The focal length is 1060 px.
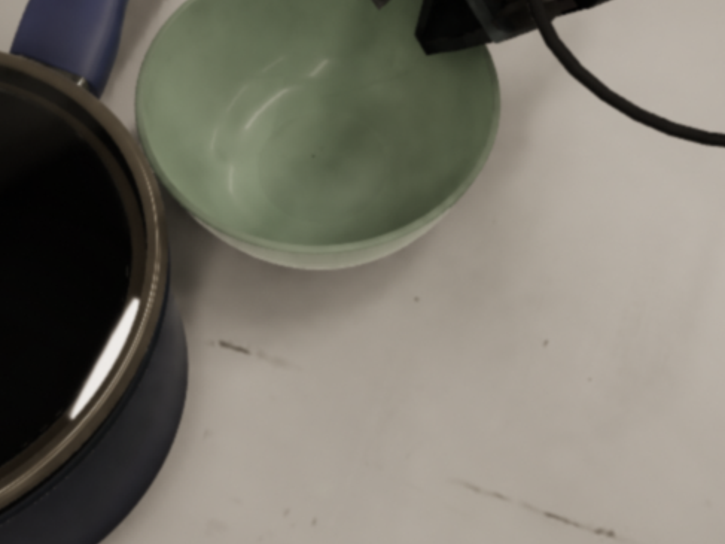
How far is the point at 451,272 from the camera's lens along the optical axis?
0.421 m

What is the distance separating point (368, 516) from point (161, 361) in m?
0.094

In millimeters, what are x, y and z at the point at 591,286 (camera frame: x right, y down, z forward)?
(91, 6, 418)

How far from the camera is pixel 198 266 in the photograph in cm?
42.2

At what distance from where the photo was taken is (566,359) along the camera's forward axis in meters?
0.403

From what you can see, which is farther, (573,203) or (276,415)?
(573,203)

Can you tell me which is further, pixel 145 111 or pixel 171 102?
pixel 171 102

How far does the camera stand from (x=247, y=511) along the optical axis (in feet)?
1.235

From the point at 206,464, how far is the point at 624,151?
0.711 ft

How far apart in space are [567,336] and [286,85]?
0.515 ft

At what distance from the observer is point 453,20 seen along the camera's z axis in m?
0.397

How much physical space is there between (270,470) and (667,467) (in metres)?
0.145

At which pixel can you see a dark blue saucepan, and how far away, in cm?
[134, 429], 33.6 cm

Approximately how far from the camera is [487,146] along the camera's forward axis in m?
0.377

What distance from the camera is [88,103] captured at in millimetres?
345

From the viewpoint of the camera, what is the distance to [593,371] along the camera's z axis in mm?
401

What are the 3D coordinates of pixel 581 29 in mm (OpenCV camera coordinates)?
(100, -111, 478)

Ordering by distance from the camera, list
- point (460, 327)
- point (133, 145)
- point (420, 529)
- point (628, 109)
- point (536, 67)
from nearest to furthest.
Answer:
1. point (628, 109)
2. point (133, 145)
3. point (420, 529)
4. point (460, 327)
5. point (536, 67)
